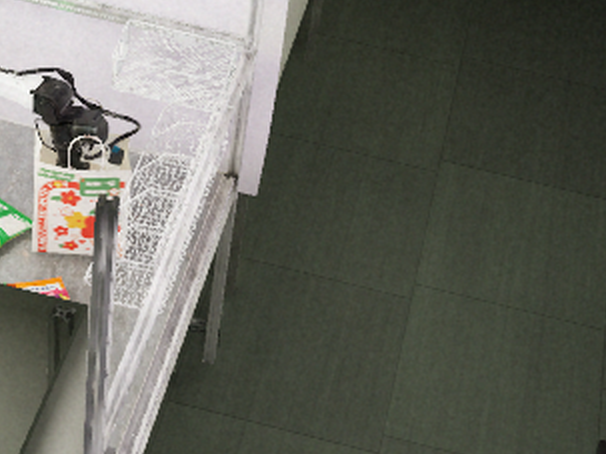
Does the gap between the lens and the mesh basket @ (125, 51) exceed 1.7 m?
yes
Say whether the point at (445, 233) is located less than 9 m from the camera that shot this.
yes
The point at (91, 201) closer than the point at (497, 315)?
yes
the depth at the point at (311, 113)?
about 4.91 m
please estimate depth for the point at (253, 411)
about 3.97 m
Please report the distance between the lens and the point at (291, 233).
about 4.48 m
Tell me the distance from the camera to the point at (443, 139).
about 4.90 m
